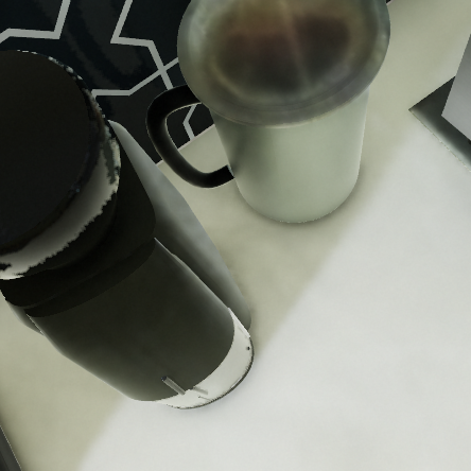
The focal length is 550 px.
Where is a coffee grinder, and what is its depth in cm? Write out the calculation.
Position in the image: (120, 245)
Edges: (19, 320), (141, 146)
Size in pixels = sqrt((141 - 19)^2 + (320 - 146)^2) = 213 px
Actual size: about 10.9 cm
Distance from the camera = focal length * actual size / size in pixels = 550 * 10.9 / 213 = 28.1 cm
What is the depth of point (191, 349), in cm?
32.2
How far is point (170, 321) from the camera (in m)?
0.29
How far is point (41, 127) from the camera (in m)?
0.21
